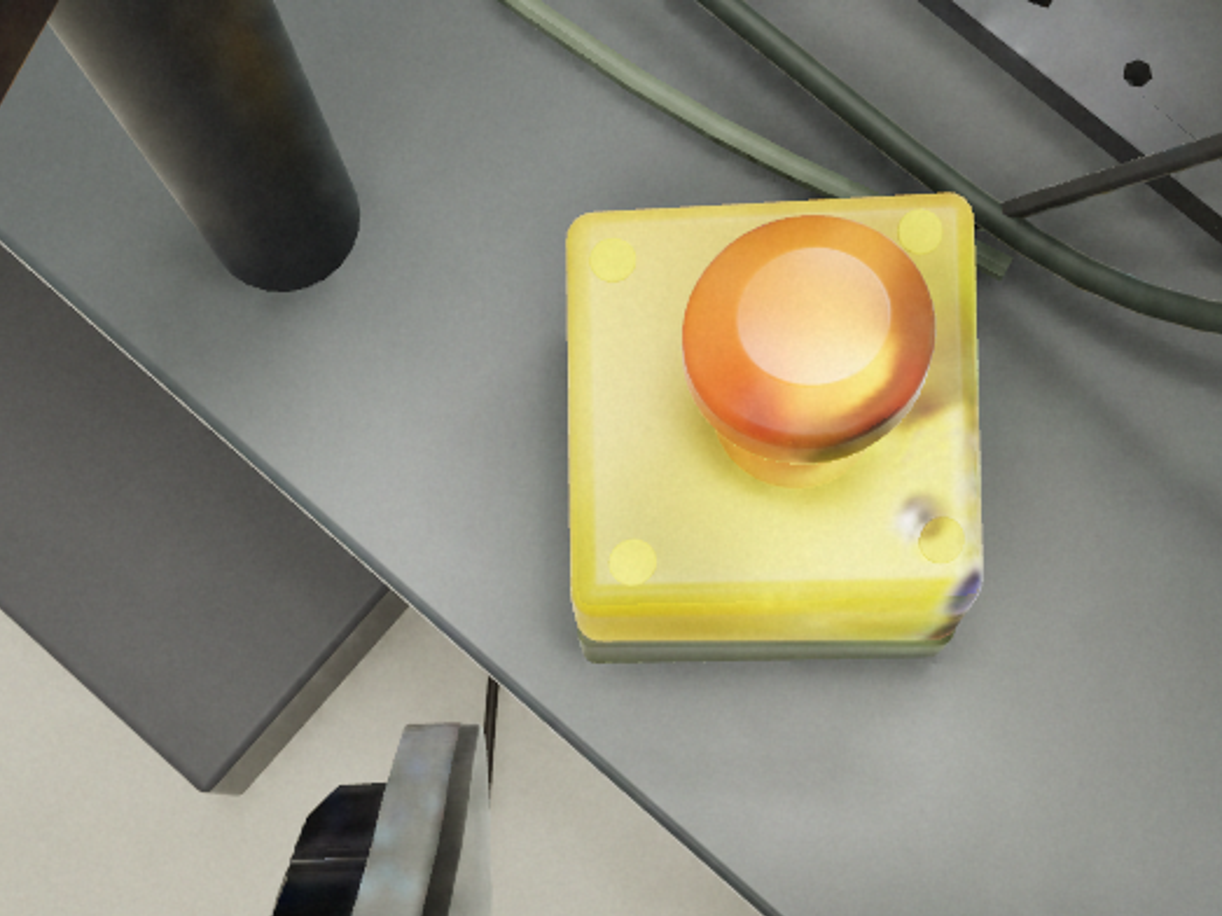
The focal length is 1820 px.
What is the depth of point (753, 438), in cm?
28.0
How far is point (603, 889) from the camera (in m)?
1.088
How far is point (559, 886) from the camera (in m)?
1.089
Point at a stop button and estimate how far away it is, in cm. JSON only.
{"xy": [720, 440], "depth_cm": 30.9}
